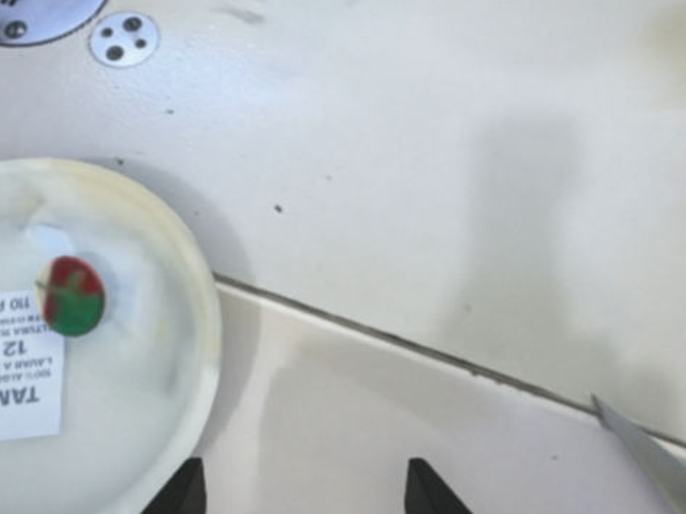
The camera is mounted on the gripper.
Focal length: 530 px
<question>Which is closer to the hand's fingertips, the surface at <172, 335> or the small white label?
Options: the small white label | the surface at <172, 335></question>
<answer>the surface at <172, 335></answer>
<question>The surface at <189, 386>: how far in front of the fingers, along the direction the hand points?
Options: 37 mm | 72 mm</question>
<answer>37 mm</answer>
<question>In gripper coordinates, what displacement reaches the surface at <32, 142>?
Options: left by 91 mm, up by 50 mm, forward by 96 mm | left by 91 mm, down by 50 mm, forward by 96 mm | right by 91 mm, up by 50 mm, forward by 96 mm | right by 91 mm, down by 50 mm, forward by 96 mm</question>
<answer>left by 91 mm, up by 50 mm, forward by 96 mm</answer>
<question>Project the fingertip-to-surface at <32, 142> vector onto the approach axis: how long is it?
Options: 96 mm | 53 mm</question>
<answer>96 mm</answer>
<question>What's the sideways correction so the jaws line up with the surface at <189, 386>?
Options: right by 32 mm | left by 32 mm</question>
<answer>left by 32 mm</answer>
